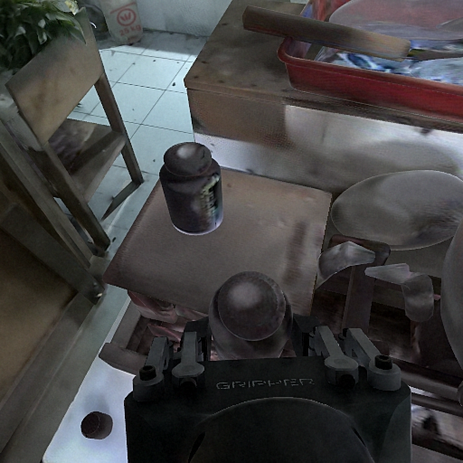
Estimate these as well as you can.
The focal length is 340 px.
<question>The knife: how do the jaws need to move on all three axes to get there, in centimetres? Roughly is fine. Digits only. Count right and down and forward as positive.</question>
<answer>[+15, -29, +24]</answer>
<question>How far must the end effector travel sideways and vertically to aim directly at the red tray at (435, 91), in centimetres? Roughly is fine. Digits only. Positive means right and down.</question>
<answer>[+23, -21]</answer>
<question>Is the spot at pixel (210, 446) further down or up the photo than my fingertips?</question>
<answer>down</answer>
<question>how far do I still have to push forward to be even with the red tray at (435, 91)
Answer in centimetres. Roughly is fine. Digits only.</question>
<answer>19</answer>
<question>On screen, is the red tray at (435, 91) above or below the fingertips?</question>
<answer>above</answer>
